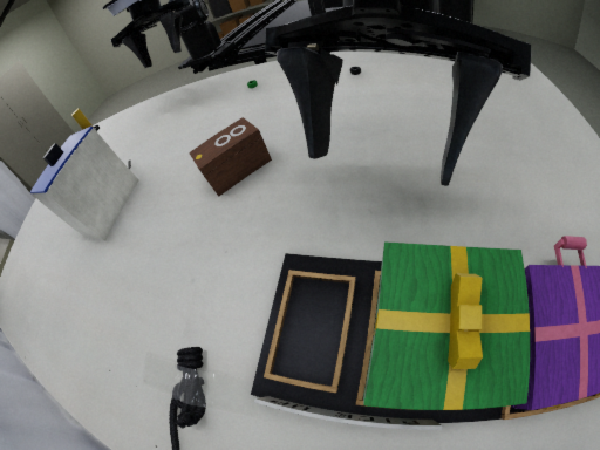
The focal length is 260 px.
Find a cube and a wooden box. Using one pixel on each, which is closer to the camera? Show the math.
Cube: pixel (457, 308), depth ~ 10.3 cm
Wooden box: pixel (229, 155), depth ~ 26.3 cm
Compare the depths: 10.3 < 26.3
Answer: cube
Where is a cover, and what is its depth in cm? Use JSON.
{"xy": [54, 161], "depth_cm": 23.8}
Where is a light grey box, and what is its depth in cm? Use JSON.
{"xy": [107, 178], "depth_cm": 30.0}
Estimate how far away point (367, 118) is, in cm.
30.9
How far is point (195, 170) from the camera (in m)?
0.332
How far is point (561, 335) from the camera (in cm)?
10.4
